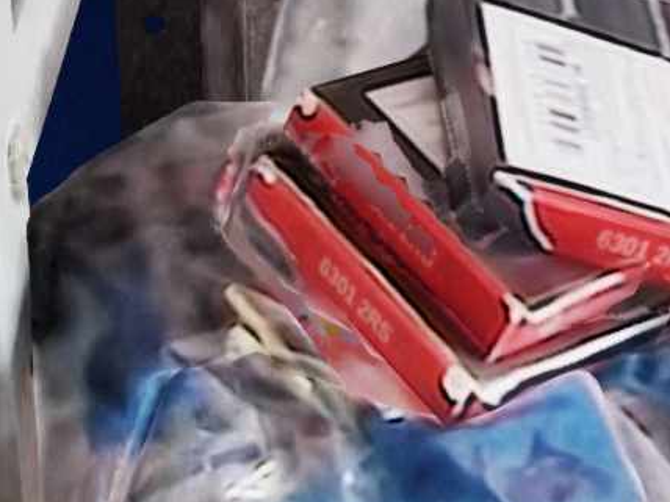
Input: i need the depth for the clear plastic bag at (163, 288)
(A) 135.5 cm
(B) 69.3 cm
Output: B
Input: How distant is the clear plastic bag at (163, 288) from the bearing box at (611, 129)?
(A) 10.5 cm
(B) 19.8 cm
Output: A
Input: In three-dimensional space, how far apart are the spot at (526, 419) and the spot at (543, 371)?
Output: 1.6 cm
